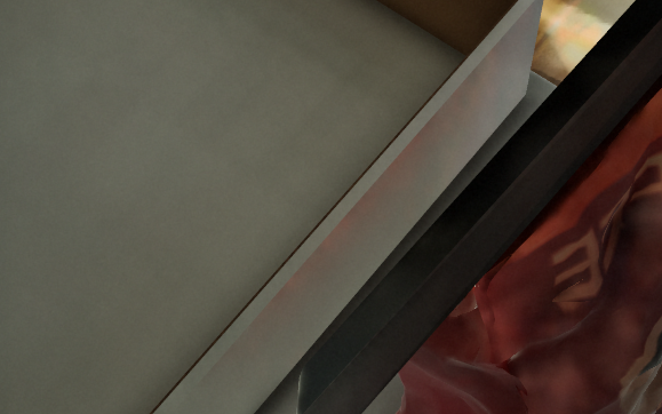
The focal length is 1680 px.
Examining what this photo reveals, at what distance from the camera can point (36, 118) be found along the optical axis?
0.402 m

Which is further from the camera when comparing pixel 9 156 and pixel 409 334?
pixel 9 156

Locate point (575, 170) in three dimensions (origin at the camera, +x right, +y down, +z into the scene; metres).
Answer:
(0.036, -0.005, 0.247)

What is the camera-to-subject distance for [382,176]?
350mm

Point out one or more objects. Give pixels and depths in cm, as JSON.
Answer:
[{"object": "red bag", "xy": [515, 356], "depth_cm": 26.9}]

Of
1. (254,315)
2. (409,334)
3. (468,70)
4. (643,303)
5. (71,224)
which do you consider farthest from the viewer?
(71,224)

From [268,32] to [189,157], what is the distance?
3.9 cm

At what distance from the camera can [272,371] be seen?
36.1 centimetres

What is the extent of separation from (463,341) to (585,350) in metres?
0.023

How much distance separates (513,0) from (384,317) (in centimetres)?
16.9

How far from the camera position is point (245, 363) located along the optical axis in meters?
0.344

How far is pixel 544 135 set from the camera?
0.759 ft

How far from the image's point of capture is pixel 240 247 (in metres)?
0.383

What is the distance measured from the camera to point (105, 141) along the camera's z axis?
1.305 feet

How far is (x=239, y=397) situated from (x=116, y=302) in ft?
0.137

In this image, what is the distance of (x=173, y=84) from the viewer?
0.405m

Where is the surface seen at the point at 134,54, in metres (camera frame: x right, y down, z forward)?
(-0.047, -0.037, 0.409)

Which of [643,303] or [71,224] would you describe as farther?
[71,224]
